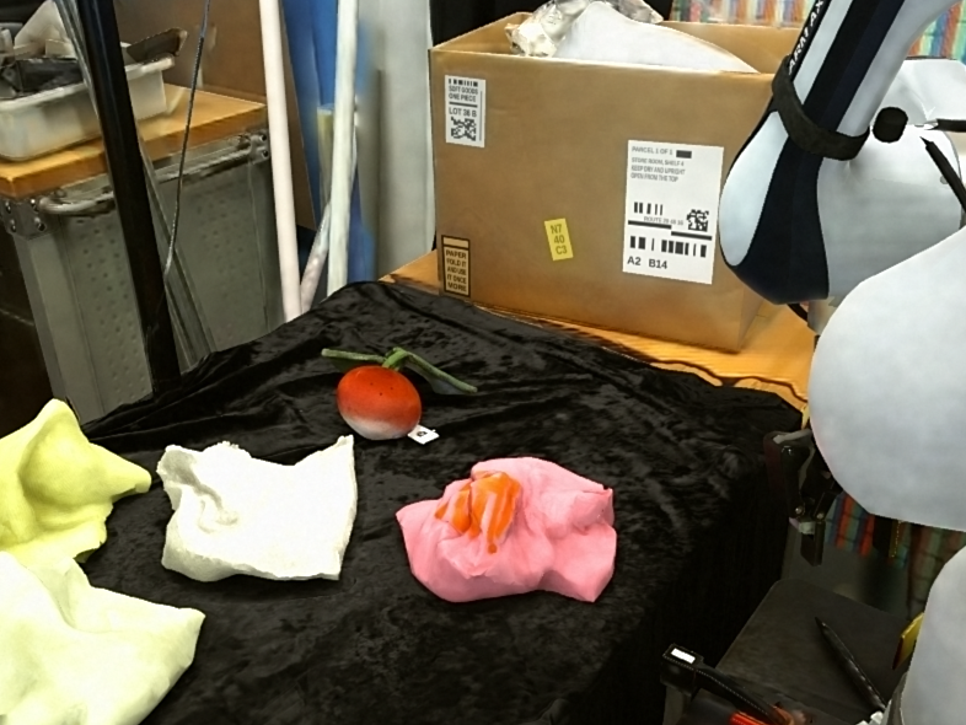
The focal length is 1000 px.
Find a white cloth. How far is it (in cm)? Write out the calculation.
Location: (210, 542)
Endpoints: (173, 515), (356, 506)
Size in the image = sqrt((356 - 173)^2 + (515 - 506)^2) = 183 px
True size ≈ 15.6 cm
Distance from the camera = focal length * true size / size in the image = 1000 * 15.6 / 183 = 85.2 cm
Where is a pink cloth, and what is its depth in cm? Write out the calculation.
Location: (475, 521)
Endpoints: (401, 529), (614, 529)
Size in the image = 614 - 401 = 213 px
True size ≈ 17.6 cm
Distance from the camera = focal length * true size / size in the image = 1000 * 17.6 / 213 = 82.6 cm
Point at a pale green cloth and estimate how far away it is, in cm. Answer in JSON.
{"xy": [84, 662], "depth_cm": 66.4}
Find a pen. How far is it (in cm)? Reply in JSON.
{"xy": [835, 645], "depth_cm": 79.3}
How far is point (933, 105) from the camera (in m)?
0.57
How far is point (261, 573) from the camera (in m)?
0.79
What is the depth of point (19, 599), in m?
0.67
